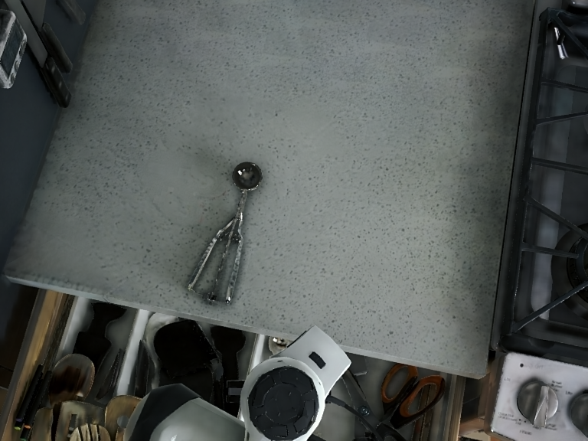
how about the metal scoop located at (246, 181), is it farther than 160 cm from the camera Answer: No.
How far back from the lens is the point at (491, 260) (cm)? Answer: Roughly 110.2 cm.
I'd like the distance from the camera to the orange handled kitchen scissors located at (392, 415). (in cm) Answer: Roughly 115.7 cm.
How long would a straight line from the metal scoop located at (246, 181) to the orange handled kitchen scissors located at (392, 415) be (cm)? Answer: Roughly 40.1 cm.
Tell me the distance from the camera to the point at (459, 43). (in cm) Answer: Roughly 121.1 cm.
